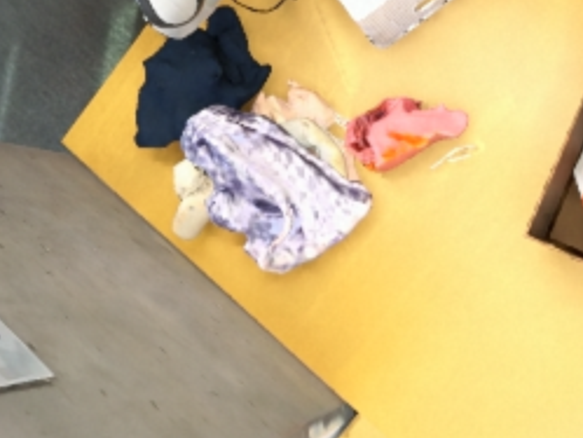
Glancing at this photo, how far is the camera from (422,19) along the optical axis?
1.530 m

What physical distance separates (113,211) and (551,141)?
79.3 centimetres

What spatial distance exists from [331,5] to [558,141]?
18.99 inches

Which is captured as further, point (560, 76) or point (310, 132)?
point (310, 132)

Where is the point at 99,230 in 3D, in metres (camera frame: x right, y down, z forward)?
(-0.317, 0.019, 1.515)

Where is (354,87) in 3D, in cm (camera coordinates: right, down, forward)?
(11.5, -23.7, 157.4)

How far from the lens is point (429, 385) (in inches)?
59.44

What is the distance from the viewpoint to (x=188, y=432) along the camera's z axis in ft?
3.666

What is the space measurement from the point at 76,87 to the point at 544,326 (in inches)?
65.97

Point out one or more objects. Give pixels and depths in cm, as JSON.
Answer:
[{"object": "patterned clothing", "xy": [300, 202], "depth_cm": 153.9}, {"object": "pink cloth", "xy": [392, 122], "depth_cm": 147.8}]

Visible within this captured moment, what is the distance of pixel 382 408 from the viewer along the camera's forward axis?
153.7 centimetres

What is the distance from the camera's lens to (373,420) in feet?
5.059

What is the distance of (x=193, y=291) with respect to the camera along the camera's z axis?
1.552 metres

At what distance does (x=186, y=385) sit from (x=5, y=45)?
1.806m

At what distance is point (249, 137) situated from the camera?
1504 millimetres

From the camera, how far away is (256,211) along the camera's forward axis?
1.542 m
